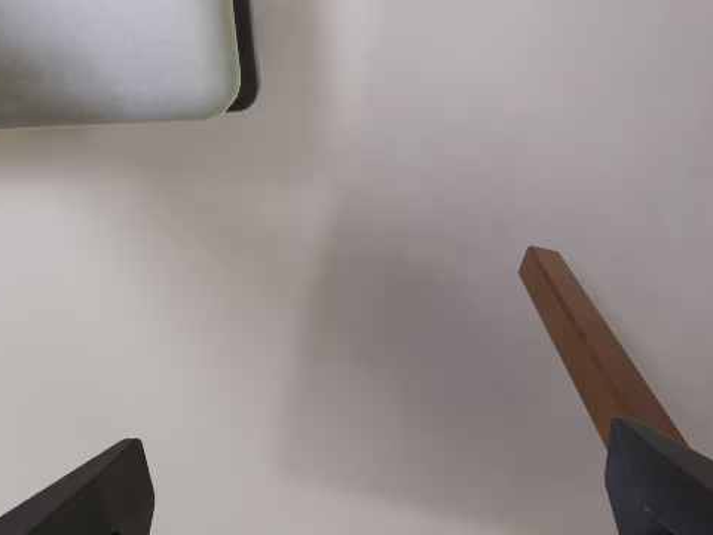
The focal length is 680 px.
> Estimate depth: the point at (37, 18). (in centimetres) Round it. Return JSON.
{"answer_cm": 57}
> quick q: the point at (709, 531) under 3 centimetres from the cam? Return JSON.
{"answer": false}
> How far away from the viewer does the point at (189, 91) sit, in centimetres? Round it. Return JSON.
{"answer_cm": 60}
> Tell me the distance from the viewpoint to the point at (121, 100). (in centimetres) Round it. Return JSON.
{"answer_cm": 60}
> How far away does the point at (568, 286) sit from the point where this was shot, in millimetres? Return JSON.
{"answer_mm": 778}
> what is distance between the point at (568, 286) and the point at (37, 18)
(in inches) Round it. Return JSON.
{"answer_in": 23}
